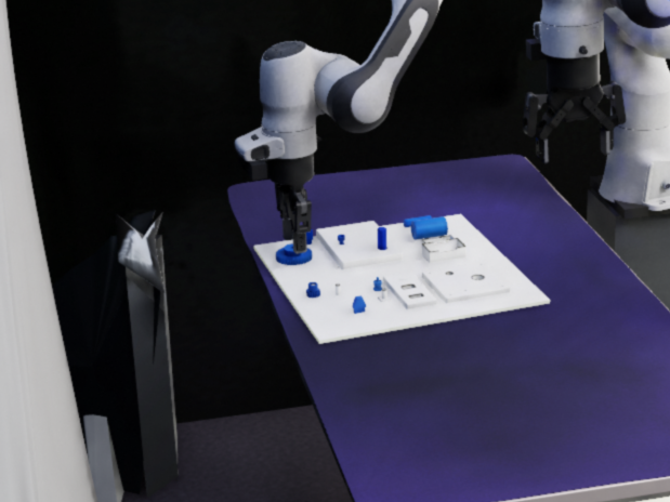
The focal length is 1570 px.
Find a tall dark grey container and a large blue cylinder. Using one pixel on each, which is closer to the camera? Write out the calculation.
Tall dark grey container: pixel (155, 437), depth ~ 351.0 cm
Large blue cylinder: pixel (429, 225), depth ~ 271.3 cm
Depths: 271.3 < 351.0
Answer: large blue cylinder
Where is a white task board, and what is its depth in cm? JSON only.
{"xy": [410, 268], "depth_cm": 261.2}
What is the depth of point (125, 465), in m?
3.531
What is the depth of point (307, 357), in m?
2.339
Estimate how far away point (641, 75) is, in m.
2.787
